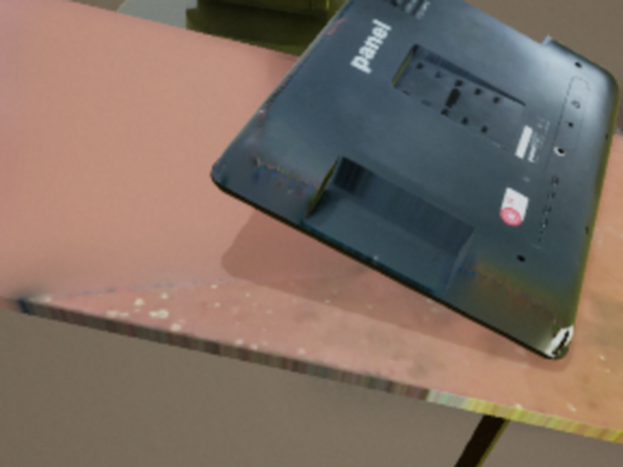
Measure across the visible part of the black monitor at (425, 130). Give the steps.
Real span: about 33.0 cm
Opposite edges: (294, 63), (596, 219)
Apparent span = sqrt((596 - 294)^2 + (219 - 63)^2) = 340 px
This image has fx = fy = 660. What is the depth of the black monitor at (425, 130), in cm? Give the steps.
Distance from the camera = focal length * real span / apparent span = 660 * 33.0 / 340 = 64.1 cm
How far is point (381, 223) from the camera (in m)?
0.591
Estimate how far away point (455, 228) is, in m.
0.593
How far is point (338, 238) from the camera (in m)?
0.564
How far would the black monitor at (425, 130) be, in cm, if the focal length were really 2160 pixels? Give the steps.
Distance from the camera = focal length * real span / apparent span = 2160 * 33.0 / 340 = 209.6 cm
